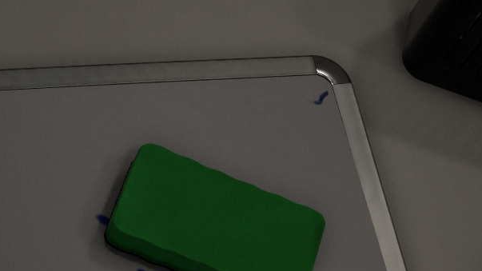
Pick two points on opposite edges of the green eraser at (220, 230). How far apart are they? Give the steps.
Actual span: about 10.5 cm
Edges: (119, 190), (312, 268)
Span in pixels = sqrt((312 - 119)^2 + (268 - 190)^2) = 208 px
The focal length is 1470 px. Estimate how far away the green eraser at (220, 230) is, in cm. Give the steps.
Depth = focal length * actual span / span in pixels = 1470 * 10.5 / 208 = 74.2 cm
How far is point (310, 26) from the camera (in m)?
0.866
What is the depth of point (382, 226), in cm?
79.8
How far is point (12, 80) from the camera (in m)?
0.772
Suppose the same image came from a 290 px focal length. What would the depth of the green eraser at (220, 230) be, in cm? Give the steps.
Depth = focal length * actual span / span in pixels = 290 * 10.5 / 208 = 14.6 cm
